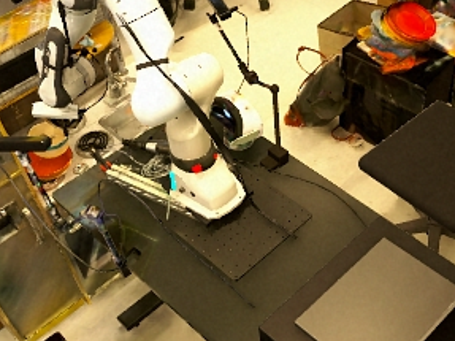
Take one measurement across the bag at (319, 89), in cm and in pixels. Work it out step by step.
Real size ~ 33.1 cm
Edge pixels: (310, 128), (328, 57)
Size in pixels = sqrt((328 - 310)**2 + (128 - 57)**2) = 73 px
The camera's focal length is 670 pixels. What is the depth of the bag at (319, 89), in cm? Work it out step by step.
Depth = focal length * real size / size in pixels = 670 * 33.1 / 73 = 303.8 cm
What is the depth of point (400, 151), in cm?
233.9
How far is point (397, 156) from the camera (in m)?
2.325
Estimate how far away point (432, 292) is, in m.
1.571
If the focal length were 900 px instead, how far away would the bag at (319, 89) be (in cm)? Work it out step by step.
Depth = focal length * real size / size in pixels = 900 * 33.1 / 73 = 408.1 cm
